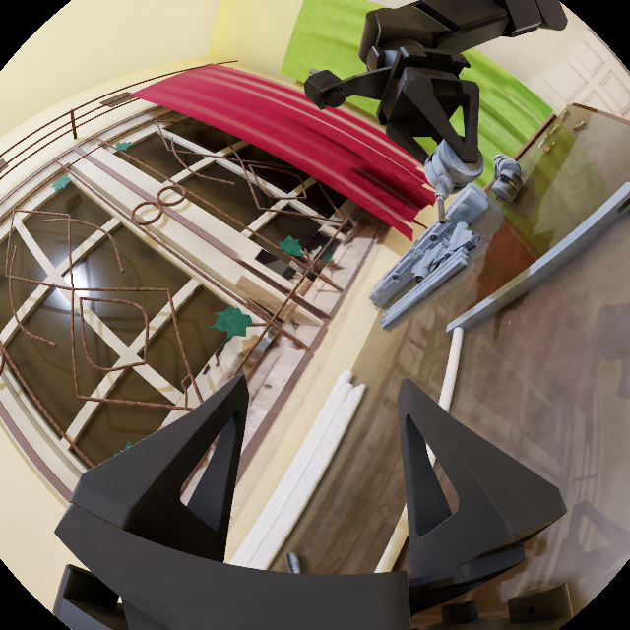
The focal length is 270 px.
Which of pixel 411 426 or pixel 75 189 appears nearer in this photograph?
pixel 411 426

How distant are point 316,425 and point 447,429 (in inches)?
20.10

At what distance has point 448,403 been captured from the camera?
237mm

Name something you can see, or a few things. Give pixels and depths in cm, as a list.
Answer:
- grey bar (585, 229): 14.6 cm
- gray joint plate (463, 236): 42.5 cm
- thick white tube (346, 390): 54.1 cm
- white rod (449, 384): 25.0 cm

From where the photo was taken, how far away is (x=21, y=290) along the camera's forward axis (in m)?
0.487

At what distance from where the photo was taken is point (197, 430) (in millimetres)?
66

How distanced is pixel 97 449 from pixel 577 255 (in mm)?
872

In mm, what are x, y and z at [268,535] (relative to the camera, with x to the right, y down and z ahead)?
(-80, 378, 361)

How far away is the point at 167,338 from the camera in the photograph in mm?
622

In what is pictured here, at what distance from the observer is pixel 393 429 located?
1.021ft

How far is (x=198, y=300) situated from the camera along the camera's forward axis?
69.2cm

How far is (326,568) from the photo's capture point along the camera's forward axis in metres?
0.205

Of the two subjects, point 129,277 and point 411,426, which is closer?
point 411,426

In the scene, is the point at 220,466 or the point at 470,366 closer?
the point at 220,466

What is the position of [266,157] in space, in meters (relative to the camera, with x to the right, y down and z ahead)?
(-0.215, -0.693, 1.063)

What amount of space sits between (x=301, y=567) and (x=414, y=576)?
282mm

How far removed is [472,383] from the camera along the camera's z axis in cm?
23.0

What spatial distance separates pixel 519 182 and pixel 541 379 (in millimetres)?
338
